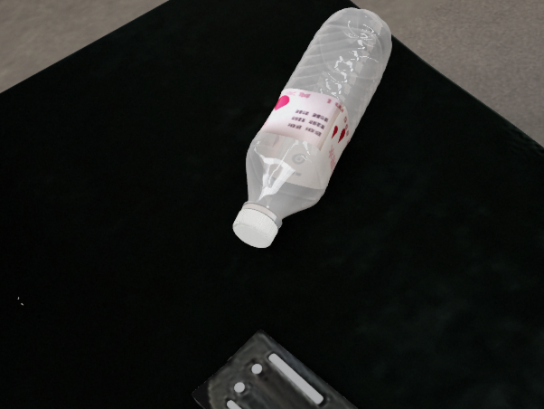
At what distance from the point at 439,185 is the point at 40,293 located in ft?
1.056

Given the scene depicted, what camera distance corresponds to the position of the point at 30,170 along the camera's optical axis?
65.1cm

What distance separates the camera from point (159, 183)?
2.012 feet

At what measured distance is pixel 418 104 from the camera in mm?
613

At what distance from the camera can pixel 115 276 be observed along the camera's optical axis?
0.563m

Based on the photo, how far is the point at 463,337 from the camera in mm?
482

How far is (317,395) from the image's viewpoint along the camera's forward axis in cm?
46.2

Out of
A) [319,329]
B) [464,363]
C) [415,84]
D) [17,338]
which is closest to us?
[464,363]

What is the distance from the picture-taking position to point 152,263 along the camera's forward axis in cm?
56.4

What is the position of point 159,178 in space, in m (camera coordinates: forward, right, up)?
(0.616, -0.096, 0.022)

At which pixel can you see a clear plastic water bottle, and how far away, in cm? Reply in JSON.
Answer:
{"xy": [314, 108], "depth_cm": 55.2}

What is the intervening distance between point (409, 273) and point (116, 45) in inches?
15.76

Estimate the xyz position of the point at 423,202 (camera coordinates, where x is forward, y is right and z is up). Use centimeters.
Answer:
(55.3, 11.5, 0.2)

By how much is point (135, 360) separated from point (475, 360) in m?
0.233

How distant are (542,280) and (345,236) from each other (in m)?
0.140

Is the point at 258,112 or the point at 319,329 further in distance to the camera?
the point at 258,112

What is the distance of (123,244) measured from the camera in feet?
1.905

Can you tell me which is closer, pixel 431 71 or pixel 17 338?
pixel 17 338
